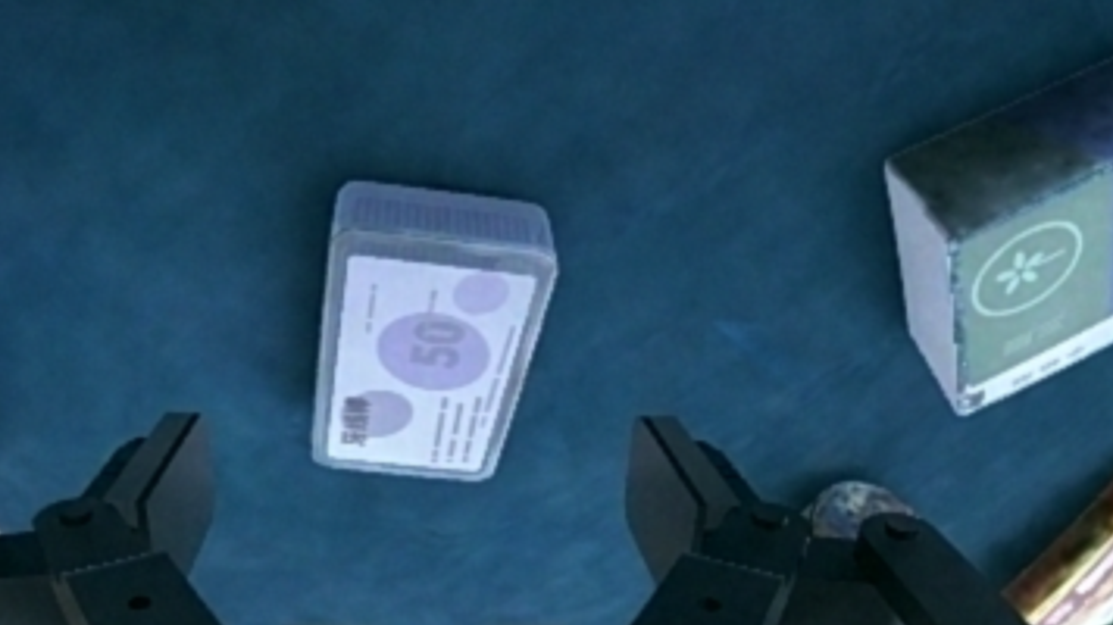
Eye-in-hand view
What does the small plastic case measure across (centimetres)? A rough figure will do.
6 cm
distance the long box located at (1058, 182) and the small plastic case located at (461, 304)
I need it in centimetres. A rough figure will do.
16 cm
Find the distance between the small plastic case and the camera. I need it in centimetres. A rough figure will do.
22 cm
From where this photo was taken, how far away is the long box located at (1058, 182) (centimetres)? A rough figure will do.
18 cm
